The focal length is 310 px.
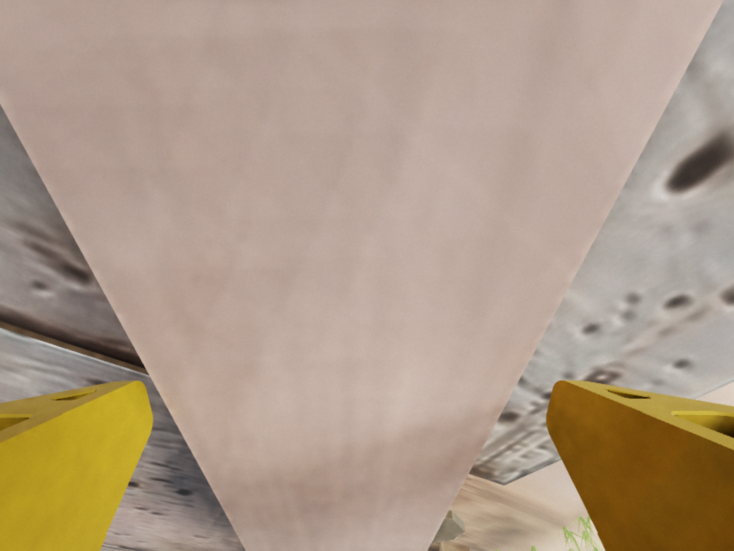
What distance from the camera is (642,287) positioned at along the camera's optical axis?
8.5 centimetres

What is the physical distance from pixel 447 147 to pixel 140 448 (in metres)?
0.088

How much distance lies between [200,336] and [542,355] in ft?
0.314

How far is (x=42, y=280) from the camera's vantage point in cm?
7.4

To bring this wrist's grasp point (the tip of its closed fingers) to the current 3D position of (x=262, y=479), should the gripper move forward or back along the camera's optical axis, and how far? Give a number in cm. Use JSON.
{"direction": "forward", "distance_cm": 1.9}

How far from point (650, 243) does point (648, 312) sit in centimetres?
2.4

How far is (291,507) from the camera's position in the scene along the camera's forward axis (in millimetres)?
106

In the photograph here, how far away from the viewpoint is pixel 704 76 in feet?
0.193

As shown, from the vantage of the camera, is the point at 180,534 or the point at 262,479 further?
the point at 180,534

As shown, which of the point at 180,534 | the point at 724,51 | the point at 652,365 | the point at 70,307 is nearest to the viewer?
the point at 724,51

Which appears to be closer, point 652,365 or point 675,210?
point 675,210

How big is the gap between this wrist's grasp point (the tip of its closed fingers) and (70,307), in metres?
0.083

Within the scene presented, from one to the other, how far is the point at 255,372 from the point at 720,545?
2.93 inches

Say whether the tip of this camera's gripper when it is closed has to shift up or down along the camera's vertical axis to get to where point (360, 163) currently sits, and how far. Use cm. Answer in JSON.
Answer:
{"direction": "up", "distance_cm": 4.4}

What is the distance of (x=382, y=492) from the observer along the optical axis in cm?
10.0

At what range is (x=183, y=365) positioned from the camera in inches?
2.44

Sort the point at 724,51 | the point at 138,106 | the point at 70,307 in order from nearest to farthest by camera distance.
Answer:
the point at 138,106 < the point at 724,51 < the point at 70,307

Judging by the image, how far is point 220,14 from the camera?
31mm

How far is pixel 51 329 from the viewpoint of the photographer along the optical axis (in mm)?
84

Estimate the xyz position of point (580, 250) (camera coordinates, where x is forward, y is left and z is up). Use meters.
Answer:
(0.051, -0.032, 0.004)

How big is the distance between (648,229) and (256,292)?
0.087 meters

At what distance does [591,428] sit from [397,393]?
39mm

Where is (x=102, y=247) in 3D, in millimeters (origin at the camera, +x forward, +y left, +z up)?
(45, 43, 4)

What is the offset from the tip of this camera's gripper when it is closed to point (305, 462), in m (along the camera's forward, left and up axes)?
(0.013, 0.014, -0.025)

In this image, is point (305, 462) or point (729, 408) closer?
point (729, 408)

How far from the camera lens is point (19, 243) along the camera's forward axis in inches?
2.67

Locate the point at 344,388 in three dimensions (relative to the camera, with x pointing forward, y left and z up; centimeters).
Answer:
(6.8, 0.6, -2.5)
